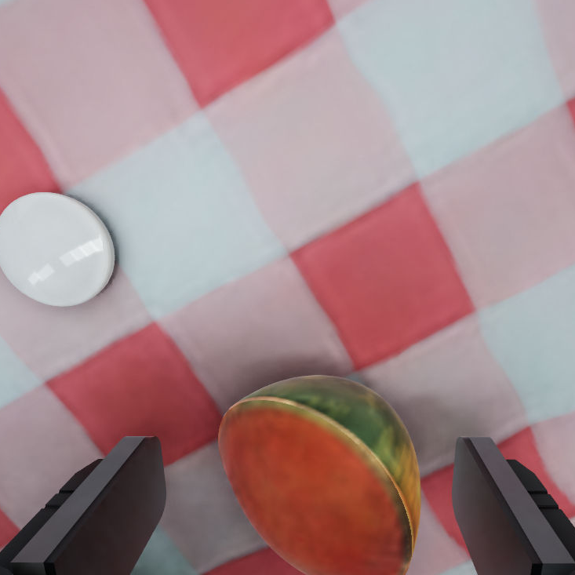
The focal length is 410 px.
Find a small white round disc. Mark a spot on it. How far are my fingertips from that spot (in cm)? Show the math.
Where the fingertips would meet: pixel (308, 465), depth ≈ 10.1 cm
Small white round disc: pixel (55, 256), depth ≈ 10.1 cm
Forward = object depth − fingertip depth = 10.1 − 10.1 = 0.0 cm
Right of the fingertips ≈ -6.3 cm
Down from the fingertips ≈ -5.2 cm
Straight-line distance = √(forward² + right² + down²) = √(0.0² + (-6.3)² + (-5.2)²) = 8.2 cm
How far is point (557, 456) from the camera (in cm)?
12.5
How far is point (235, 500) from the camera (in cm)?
12.9
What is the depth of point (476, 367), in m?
0.12
